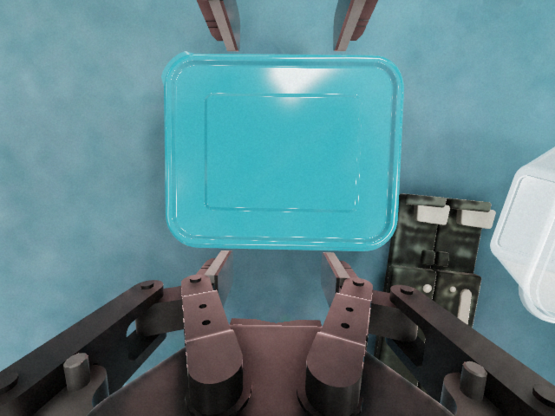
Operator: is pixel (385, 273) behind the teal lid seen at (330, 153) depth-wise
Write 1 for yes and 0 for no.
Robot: 1
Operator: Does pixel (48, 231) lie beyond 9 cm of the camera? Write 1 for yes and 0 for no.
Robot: 1
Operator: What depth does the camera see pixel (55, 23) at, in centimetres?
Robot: 17.3 cm
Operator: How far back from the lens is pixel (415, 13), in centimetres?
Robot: 16.6 cm
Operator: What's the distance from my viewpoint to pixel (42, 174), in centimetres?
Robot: 18.4 cm
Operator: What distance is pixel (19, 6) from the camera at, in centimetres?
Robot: 17.2 cm
